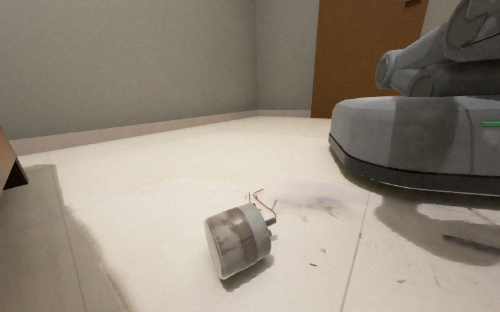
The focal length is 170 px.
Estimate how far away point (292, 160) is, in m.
0.77
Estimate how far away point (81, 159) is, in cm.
91.6
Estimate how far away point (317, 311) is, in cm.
22.7
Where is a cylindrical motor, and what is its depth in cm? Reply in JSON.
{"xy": [240, 245], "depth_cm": 24.4}
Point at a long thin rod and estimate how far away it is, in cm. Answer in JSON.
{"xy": [454, 239], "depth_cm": 32.1}
